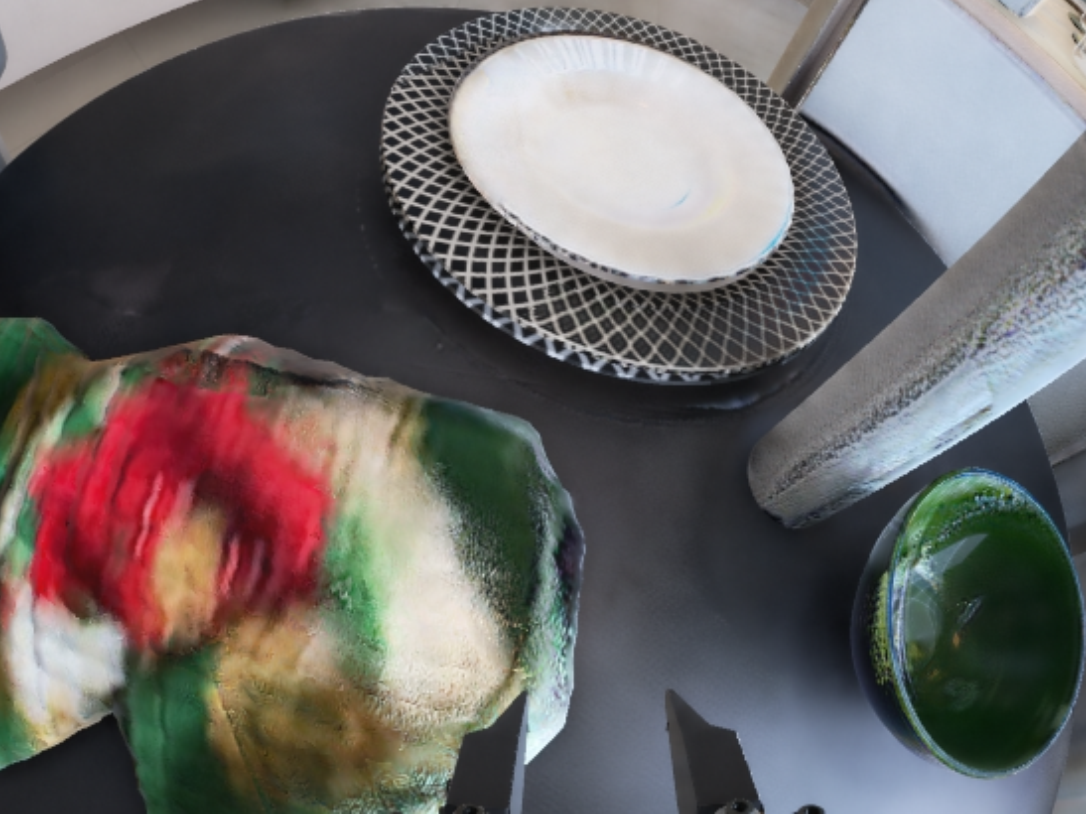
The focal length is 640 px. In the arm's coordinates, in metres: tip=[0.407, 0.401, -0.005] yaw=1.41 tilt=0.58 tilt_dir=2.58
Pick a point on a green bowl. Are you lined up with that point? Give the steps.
Green bowl: at (983, 693)
Where the gripper would land: (547, 693)
Gap right in the picture ≈ 0.203 m
Gap up in the picture ≈ -0.023 m
Picture right, in the arm's axes = (cos(yaw), sin(yaw)) = (cos(1.41), sin(1.41)) = (0.160, 0.987)
Picture up, in the arm's axes = (-sin(yaw), cos(yaw)) = (-0.987, 0.160)
Move = gap right × picture right + gap up × picture up = 0.203 × (0.160, 0.987) + (-0.023) × (-0.987, 0.160) = (0.055, 0.197) m
New position = tip + move = (0.407, 0.401) + (0.055, 0.197) = (0.462, 0.598) m
Length of the move = √(0.055² + 0.197²) = 0.205 m
Lined up (within 0.02 m)? 0.205 ≥ 0.02, so no
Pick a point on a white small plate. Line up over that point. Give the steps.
White small plate: at (618, 126)
Where the gripper would land: (547, 693)
Gap right in the picture ≈ 0.030 m
Gap up in the picture ≈ 0.289 m
Picture right, in the arm's axes = (cos(yaw), sin(yaw)) = (cos(1.41), sin(1.41)) = (0.160, 0.987)
Picture up, in the arm's axes = (-sin(yaw), cos(yaw)) = (-0.987, 0.160)
Move = gap right × picture right + gap up × picture up = 0.030 × (0.160, 0.987) + 0.289 × (-0.987, 0.160) = (-0.280, 0.076) m
New position = tip + move = (0.407, 0.401) + (-0.280, 0.076) = (0.127, 0.477) m
Length of the move = √((-0.280)² + 0.076²) = 0.290 m
Lined up already (within 0.02 m)? 0.290 ≥ 0.02, so no
